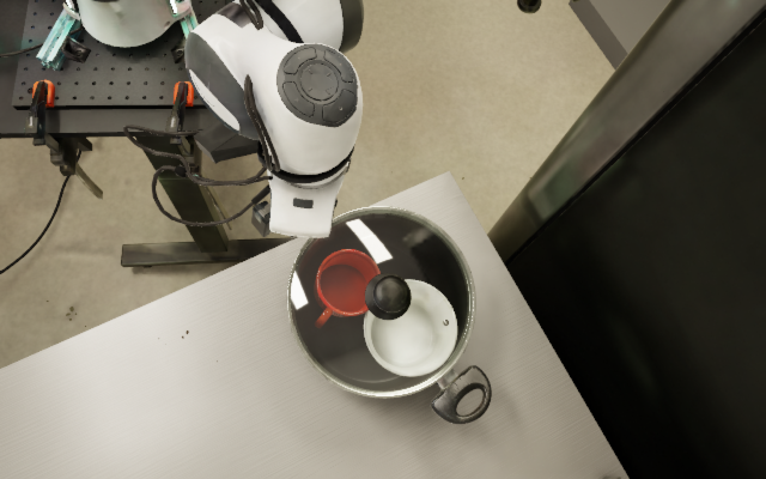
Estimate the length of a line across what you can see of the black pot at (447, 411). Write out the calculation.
Physical span ≈ 8.0 cm
Edge pixels: (439, 415), (486, 376)
Span in pixels = √((486 - 439)² + (415 - 376)²) = 61 px
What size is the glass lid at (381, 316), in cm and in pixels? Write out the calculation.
Physical span ≈ 24.5 cm
Edge pixels: (381, 205), (381, 397)
Span in pixels = 397 - 205 = 192 px
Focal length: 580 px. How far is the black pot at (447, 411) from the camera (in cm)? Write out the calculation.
Distance from the camera = focal length · physical span / span in pixels = 580 · 8.0 / 61 = 76.1 cm
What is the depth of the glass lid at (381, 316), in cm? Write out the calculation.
Distance from the camera = focal length · physical span / span in pixels = 580 · 24.5 / 192 = 74.0 cm
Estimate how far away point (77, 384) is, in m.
0.792
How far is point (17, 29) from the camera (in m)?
0.913
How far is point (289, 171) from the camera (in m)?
0.566
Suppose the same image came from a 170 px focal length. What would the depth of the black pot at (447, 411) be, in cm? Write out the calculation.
Distance from the camera = focal length · physical span / span in pixels = 170 · 8.0 / 61 = 22.3 cm
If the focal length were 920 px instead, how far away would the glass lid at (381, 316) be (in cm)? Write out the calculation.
Distance from the camera = focal length · physical span / span in pixels = 920 · 24.5 / 192 = 117.4 cm
